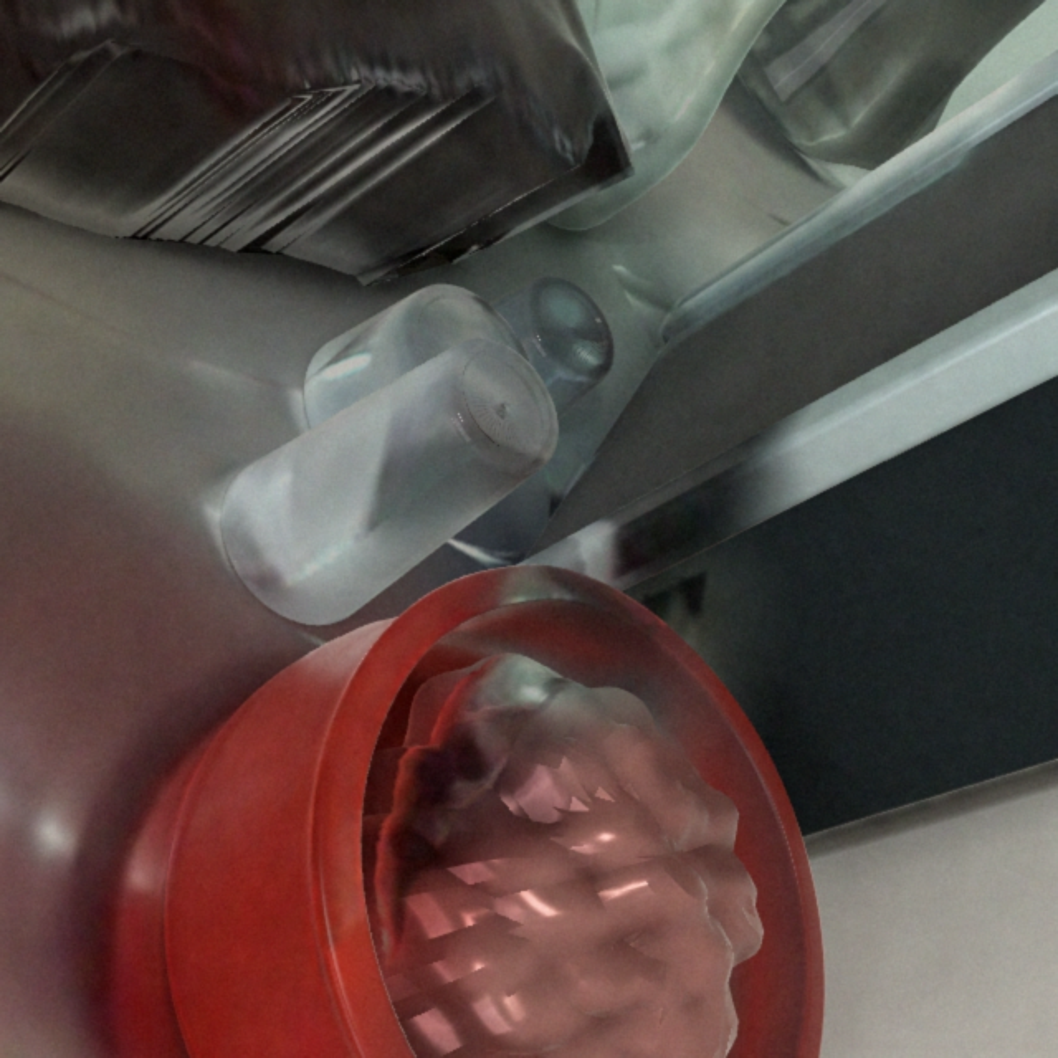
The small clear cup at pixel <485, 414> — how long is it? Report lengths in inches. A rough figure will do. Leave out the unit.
4
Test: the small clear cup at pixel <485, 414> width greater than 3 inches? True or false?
False
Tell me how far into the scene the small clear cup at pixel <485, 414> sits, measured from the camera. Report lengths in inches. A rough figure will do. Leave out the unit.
13
